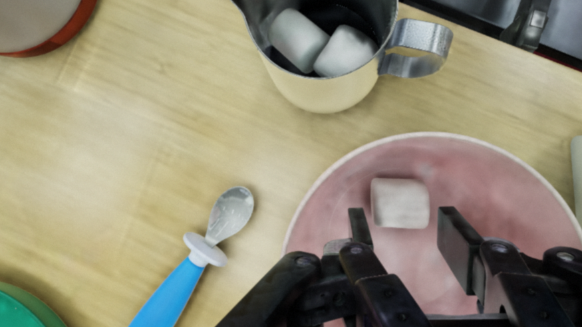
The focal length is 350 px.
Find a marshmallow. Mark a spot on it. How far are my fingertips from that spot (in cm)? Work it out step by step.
Where the fingertips would meet: at (400, 225), depth ≈ 16.7 cm
Marshmallow: at (399, 207), depth ≈ 19.3 cm
Ahead = object depth − fingertip depth = 19.3 − 16.7 = 2.6 cm
Right of the fingertips ≈ 0.6 cm
Down from the fingertips ≈ -0.3 cm
Distance = √(ahead² + right² + down²) = √(2.6² + 0.6² + (-0.3)²) = 2.7 cm
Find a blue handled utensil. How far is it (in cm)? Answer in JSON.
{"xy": [241, 209], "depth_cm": 23.1}
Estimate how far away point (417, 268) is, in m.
0.217
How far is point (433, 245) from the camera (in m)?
0.218
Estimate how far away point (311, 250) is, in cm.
21.1
